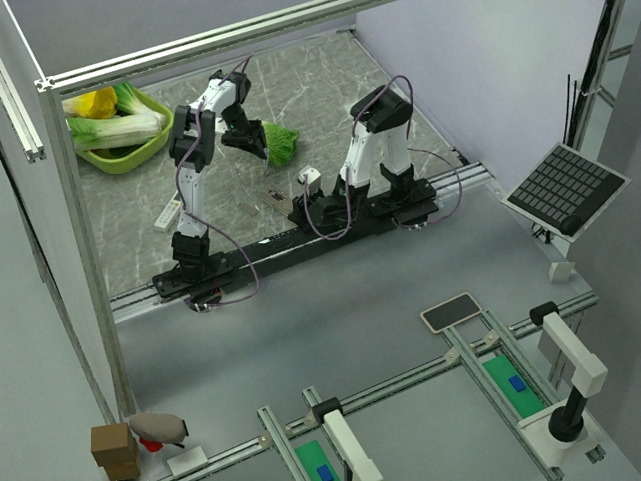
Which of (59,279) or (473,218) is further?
(473,218)

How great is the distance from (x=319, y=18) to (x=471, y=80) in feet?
3.748

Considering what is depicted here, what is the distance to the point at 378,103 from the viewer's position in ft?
7.744

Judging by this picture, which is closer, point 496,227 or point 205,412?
point 205,412

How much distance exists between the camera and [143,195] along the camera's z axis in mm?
2703

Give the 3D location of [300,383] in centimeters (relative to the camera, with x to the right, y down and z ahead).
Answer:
(-4.8, 33.9, 229.9)

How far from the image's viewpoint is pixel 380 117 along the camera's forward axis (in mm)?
2316

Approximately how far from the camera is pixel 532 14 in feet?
7.761

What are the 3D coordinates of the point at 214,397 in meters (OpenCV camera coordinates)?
(-0.247, 0.366, 2.271)

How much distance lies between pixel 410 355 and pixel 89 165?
1.091m

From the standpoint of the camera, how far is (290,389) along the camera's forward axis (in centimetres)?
228.8

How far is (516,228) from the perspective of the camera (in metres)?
2.640

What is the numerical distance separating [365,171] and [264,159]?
30.9cm

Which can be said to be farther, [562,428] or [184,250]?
[184,250]

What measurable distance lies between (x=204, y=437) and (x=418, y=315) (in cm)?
61.9

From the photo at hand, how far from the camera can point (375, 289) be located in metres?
2.492

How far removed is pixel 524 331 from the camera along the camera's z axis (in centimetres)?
241.4
